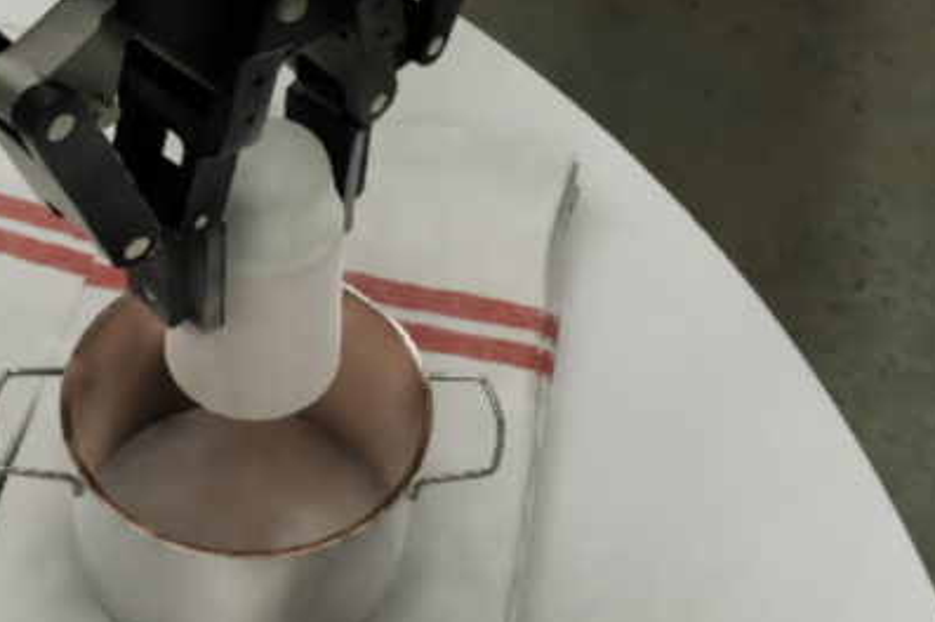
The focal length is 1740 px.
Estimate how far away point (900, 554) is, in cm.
51.3
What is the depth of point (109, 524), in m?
0.424
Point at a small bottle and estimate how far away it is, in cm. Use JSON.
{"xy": [264, 323], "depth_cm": 39.2}
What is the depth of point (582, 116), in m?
0.631
